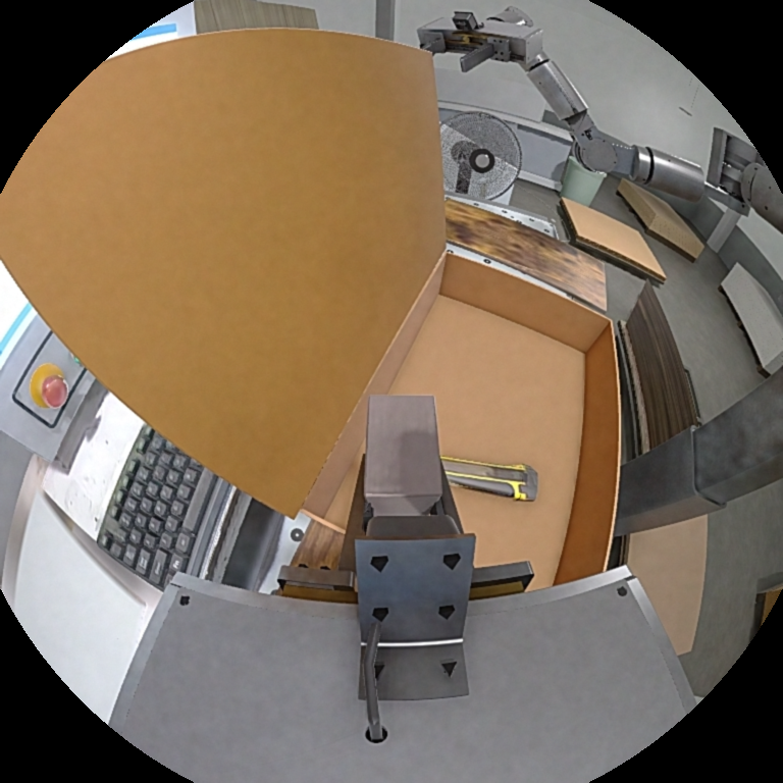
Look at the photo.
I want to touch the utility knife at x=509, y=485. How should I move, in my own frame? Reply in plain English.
0.115 metres to the right, 0.095 metres down and 0.083 metres forward, gripper frame.
